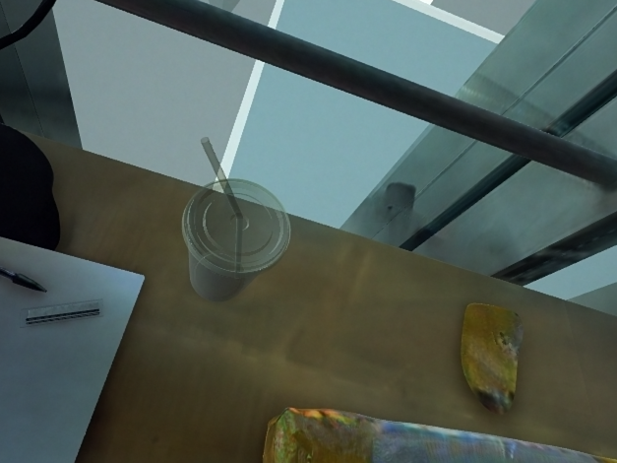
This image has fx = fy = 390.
Where along the depth axis is the yellow tapered scrap near column 493, row 382, counting from the camera, in inches?
Answer:
19 in
What's the distance from my viewpoint to the small clear rectangular strip near column 47, row 315, in inches?
Answer:
13 in
Estimate the camera's range to the straw near column 230, row 197. Answer in inches.
Answer:
12 in
Camera-to-pixel column 463, row 449 range, in inches?
Answer:
15 in
